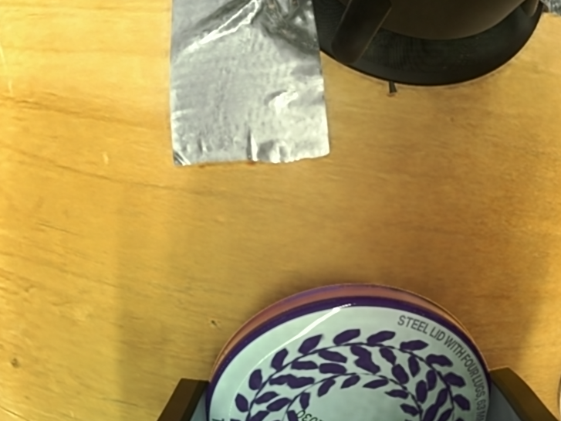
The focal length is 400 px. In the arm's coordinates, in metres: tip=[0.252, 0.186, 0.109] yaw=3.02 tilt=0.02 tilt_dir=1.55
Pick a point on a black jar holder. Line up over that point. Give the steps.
Black jar holder: pixel (459, 16)
Where the gripper would land: (339, 342)
Offset right in the picture ≈ 0.029 m
Offset up in the picture ≈ 0.096 m
Picture right, in the arm's axes = (cos(yaw), sin(yaw)) = (cos(3.02), sin(3.02)) = (-0.993, 0.121)
Picture up, in the arm's axes = (-sin(yaw), cos(yaw)) = (-0.121, -0.993)
Move = offset right × picture right + offset up × picture up = 0.029 × (-0.993, 0.121) + 0.096 × (-0.121, -0.993) = (-0.040, -0.092) m
Goal = tip + move = (0.252, 0.186) + (-0.040, -0.092) = (0.212, 0.094) m
Distance to move = √((-0.040)² + (-0.092)²) = 0.100 m
Lined up already (within 0.02 m)? 0.100 ≥ 0.02, so no
